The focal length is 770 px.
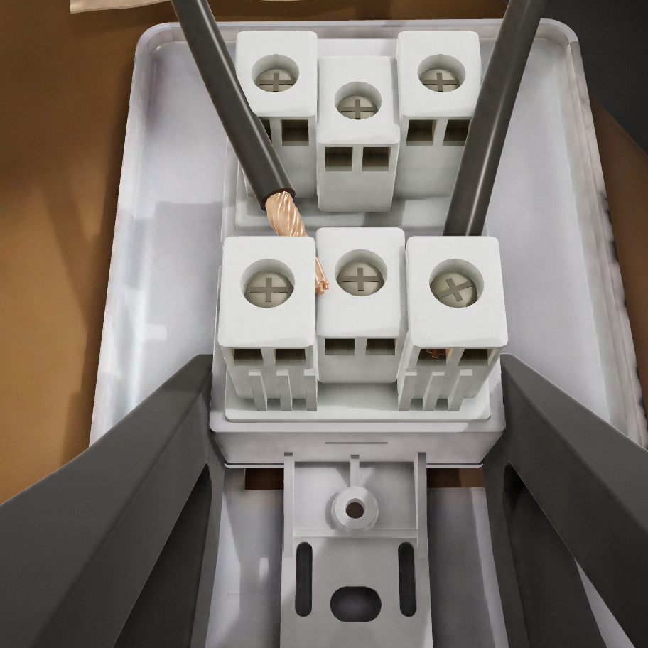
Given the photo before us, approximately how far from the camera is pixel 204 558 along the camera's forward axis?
0.295 feet

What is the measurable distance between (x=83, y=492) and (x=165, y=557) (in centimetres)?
3.1

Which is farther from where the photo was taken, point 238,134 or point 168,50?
point 168,50

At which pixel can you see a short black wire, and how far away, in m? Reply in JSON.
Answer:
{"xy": [202, 22], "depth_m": 0.089}

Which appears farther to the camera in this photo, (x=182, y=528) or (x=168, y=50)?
(x=168, y=50)

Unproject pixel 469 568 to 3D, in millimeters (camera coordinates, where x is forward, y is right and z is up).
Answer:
(106, 20, -34)

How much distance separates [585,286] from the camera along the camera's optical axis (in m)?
0.121

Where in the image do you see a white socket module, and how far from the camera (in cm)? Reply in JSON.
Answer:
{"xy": [383, 188], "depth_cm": 9.4}

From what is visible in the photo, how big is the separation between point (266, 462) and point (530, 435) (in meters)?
0.037

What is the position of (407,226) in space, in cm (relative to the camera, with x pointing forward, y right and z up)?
(9.8, 1.1, 1.3)

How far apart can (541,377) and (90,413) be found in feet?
0.222

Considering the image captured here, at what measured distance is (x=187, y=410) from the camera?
0.079 metres

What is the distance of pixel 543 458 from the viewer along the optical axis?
0.076 m

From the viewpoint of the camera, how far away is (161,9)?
15.0cm

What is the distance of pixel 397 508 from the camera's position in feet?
0.327

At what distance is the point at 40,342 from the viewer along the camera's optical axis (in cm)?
12.2

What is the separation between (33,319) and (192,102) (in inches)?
1.87

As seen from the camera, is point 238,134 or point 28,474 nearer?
point 238,134

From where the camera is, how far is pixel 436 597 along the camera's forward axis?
4.12 inches
